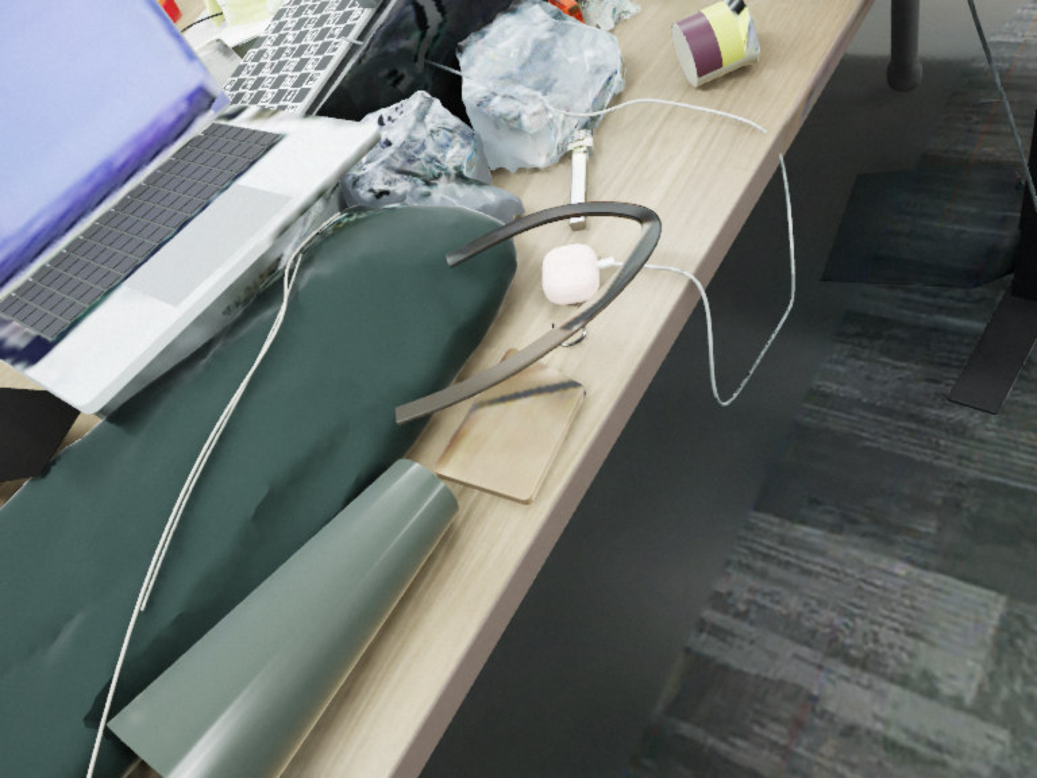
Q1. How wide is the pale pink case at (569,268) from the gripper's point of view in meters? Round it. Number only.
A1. 0.05

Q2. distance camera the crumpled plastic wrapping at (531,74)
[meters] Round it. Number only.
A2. 0.86

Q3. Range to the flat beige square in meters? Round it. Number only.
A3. 0.68

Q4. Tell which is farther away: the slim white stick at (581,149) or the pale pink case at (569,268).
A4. slim white stick

